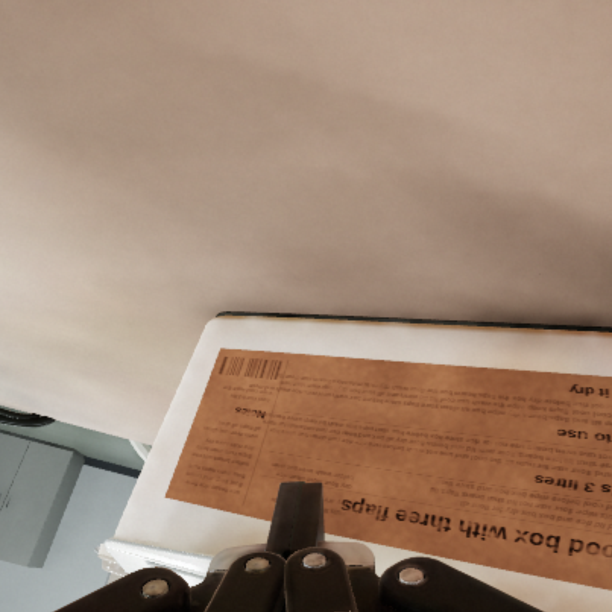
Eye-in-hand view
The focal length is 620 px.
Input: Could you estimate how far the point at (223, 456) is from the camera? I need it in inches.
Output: about 8.8 inches
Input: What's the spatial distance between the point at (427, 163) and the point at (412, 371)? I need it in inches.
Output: about 3.3 inches
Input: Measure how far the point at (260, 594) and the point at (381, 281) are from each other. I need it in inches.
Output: about 4.8 inches
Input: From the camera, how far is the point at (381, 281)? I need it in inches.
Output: about 8.1 inches
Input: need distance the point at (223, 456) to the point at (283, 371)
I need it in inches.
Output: about 1.5 inches
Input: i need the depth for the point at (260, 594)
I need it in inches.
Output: about 4.2 inches
